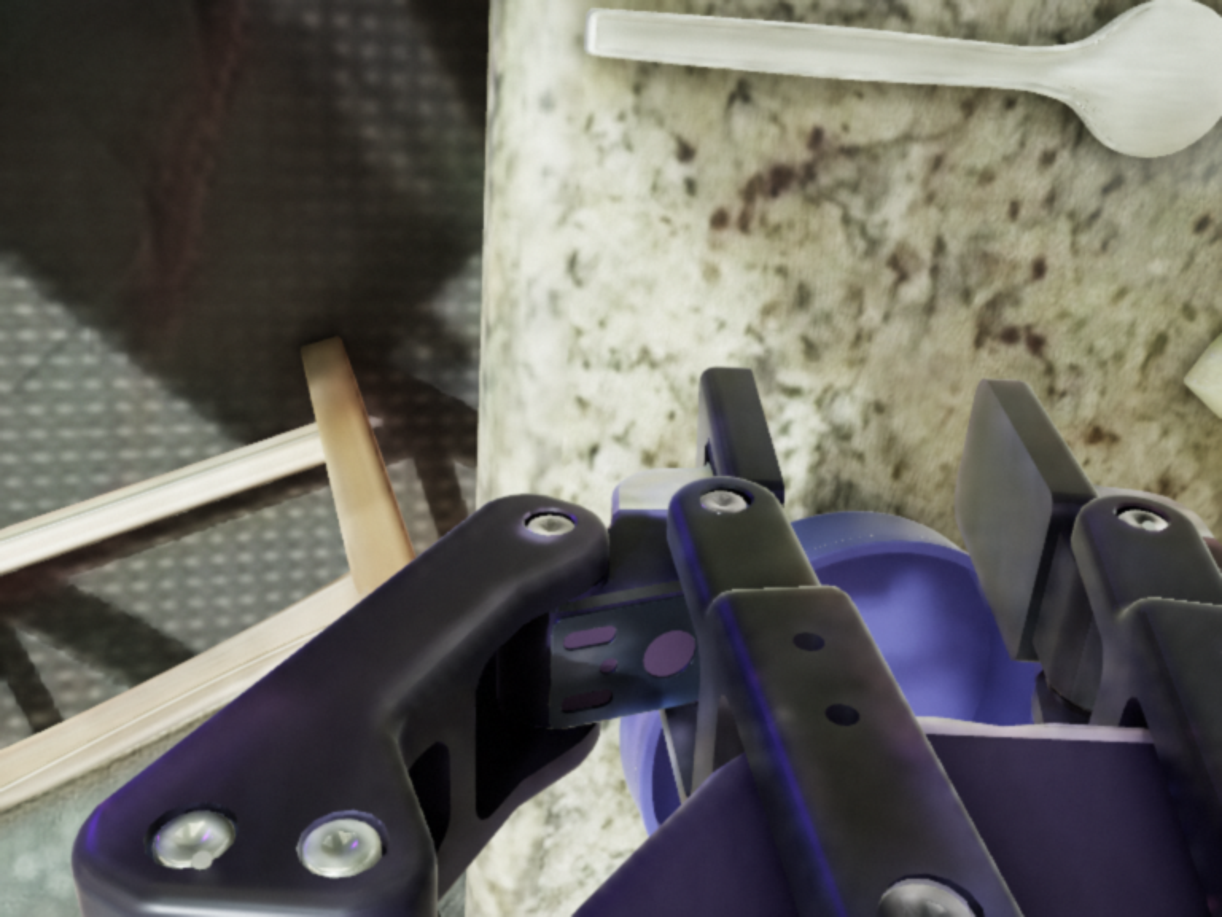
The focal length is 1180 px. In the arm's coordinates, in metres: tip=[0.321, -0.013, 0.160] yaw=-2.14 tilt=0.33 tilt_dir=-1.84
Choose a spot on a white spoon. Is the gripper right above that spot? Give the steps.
White spoon: pixel (1148, 105)
Going straight down, the gripper lands at: (613, 266)
Offset right in the image ~ 0.125 m
Offset up in the image ~ 0.038 m
Image right, in the arm's axes = (cos(yaw), sin(yaw)) = (cos(-2.14), sin(-2.14)) = (-0.539, -0.842)
Image up, in the arm's axes = (-sin(yaw), cos(yaw)) = (0.842, -0.539)
Move = offset right * image right + offset up * image up = 0.125 * (-0.539, -0.842) + 0.038 * (0.842, -0.539) = (-0.035, -0.126) m
New position = tip + move = (0.321, -0.013) + (-0.035, -0.126) = (0.286, -0.139) m
Length of the move = sqrt((-0.035)**2 + (-0.126)**2) = 0.131 m
Lined up (within 0.02 m)? 0.131 >= 0.02, so no
